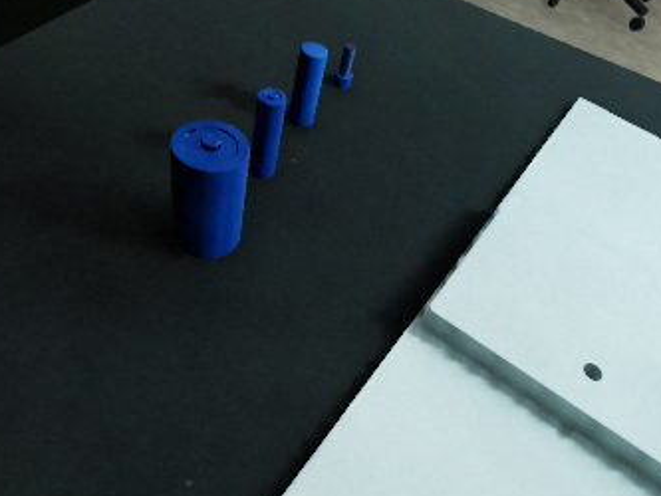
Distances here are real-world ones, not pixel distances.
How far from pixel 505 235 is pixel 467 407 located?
100 millimetres

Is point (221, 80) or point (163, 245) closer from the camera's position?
point (163, 245)

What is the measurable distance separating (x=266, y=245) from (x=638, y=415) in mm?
186

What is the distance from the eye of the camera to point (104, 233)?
27.2cm

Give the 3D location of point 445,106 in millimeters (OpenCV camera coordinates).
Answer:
(81, -101, 405)

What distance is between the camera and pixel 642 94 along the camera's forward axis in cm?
47.6

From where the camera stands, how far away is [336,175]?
0.334m

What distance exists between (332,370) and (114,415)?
0.092 m

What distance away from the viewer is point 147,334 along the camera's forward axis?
242 millimetres

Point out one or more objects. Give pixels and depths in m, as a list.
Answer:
- blue thin cylinder (266, 122): 0.289 m
- blue large cylinder (201, 145): 0.239 m
- blue medium peg (316, 54): 0.320 m

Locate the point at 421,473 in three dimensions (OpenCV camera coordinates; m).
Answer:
(0.036, 0.089, 0.221)

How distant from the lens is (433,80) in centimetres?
42.4

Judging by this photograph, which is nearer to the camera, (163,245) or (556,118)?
(163,245)

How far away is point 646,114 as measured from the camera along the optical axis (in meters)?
0.455

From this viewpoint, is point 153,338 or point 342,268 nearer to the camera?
point 153,338

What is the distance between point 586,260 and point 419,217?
3.58 inches

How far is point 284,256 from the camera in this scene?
286mm

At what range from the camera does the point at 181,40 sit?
39.1 centimetres
